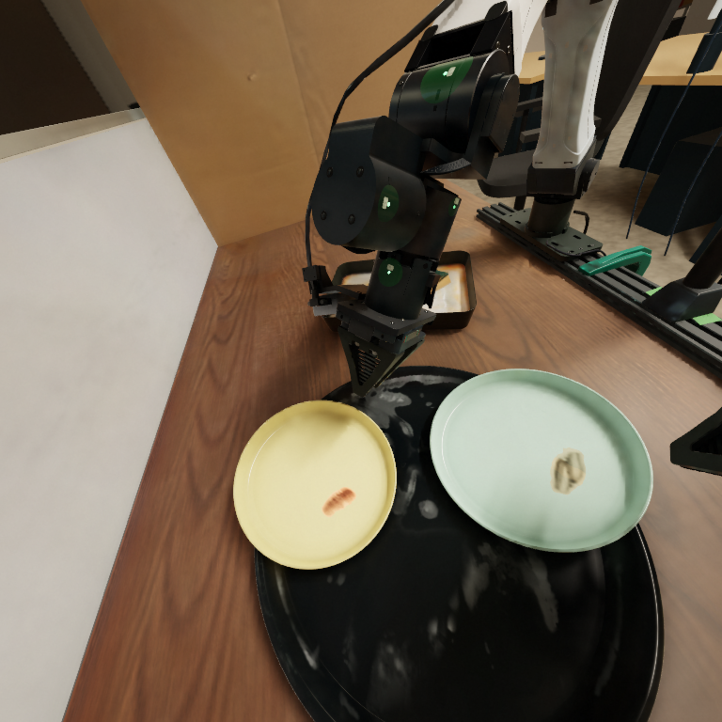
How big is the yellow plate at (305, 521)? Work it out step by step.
Real span ≈ 18.6 cm
Edges: (253, 545), (375, 423)
Span in pixels = √((375 − 253)² + (545 − 423)²) = 173 px
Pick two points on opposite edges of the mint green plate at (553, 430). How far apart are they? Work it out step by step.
Real span ≈ 18.2 cm
Edges: (503, 538), (580, 383)
Span in pixels = √((580 − 503)² + (538 − 383)²) = 173 px
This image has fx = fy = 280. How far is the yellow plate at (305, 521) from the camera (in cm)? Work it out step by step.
Distance = focal length × real span / span in pixels = 280 × 18.6 / 173 = 30.1 cm
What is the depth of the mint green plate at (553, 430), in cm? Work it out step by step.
Distance = focal length × real span / span in pixels = 280 × 18.2 / 173 = 29.5 cm
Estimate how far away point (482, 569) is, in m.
0.257
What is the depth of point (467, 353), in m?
0.428
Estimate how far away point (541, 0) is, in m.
0.206
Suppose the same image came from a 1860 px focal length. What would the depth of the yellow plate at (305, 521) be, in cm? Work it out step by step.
Distance = focal length × real span / span in pixels = 1860 × 18.6 / 173 = 200.0 cm
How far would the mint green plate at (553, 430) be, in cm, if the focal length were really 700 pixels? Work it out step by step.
Distance = focal length × real span / span in pixels = 700 × 18.2 / 173 = 73.6 cm
